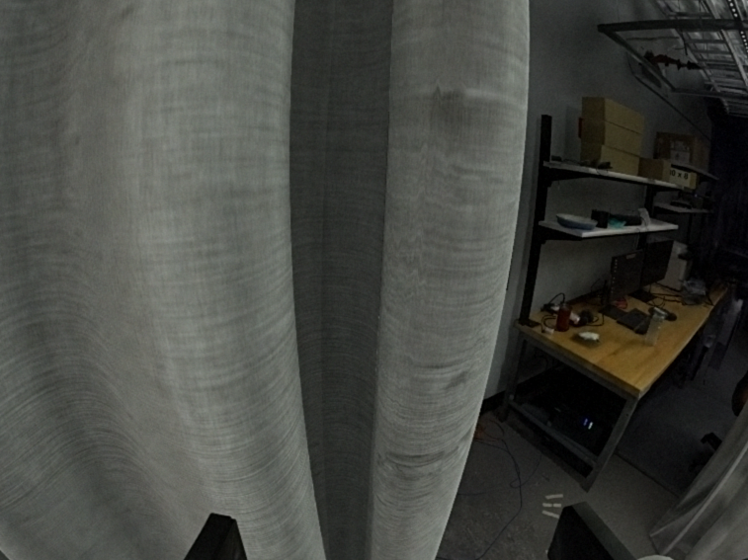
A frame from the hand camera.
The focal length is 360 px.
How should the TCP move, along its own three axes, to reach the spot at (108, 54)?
0.101 m left, 0.147 m up and 0.008 m forward
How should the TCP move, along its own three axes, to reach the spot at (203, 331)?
0.068 m left, 0.049 m up and 0.033 m forward
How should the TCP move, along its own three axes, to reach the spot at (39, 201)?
0.180 m left, 0.105 m up and 0.046 m forward
